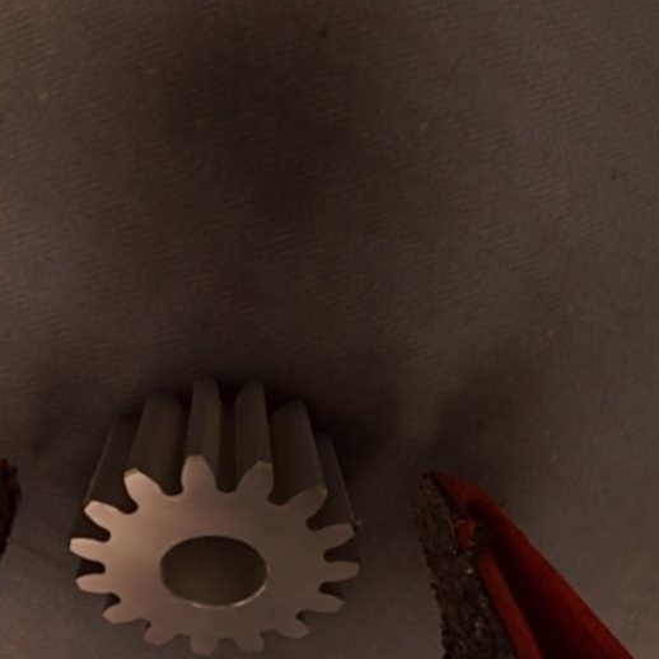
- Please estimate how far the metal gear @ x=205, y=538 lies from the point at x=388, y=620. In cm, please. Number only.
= 5.5
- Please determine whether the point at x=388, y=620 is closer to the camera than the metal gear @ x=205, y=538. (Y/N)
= N.
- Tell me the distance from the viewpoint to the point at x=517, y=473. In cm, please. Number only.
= 11.1
